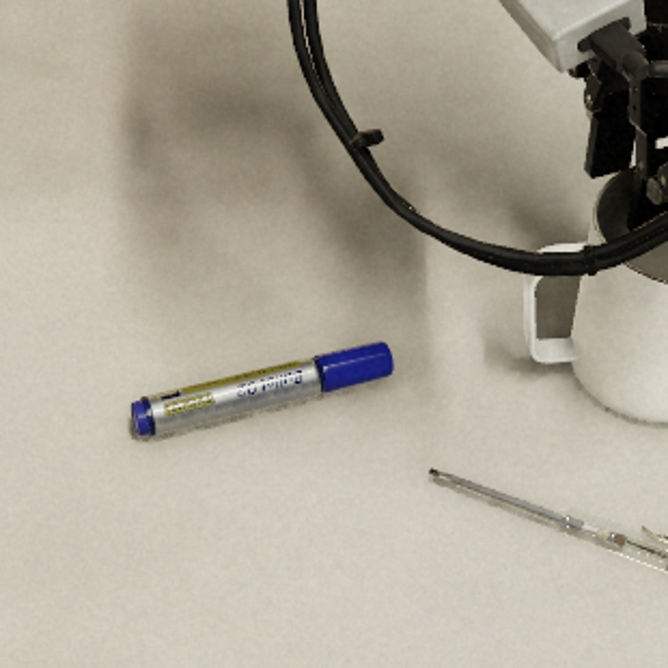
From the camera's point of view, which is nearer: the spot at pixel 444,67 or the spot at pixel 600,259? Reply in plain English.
The spot at pixel 600,259 is the nearer one.
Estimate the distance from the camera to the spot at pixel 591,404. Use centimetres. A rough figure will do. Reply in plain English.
Roughly 85 centimeters from the viewpoint.
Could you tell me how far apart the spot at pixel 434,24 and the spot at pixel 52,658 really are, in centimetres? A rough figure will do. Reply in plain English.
Just about 48 centimeters.
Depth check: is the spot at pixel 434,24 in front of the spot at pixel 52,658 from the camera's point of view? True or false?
false
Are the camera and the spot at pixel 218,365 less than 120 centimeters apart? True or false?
true
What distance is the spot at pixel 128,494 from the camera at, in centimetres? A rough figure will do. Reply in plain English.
Its depth is about 81 centimeters.
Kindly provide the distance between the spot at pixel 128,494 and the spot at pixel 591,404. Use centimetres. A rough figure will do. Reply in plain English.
Looks like 23 centimeters.
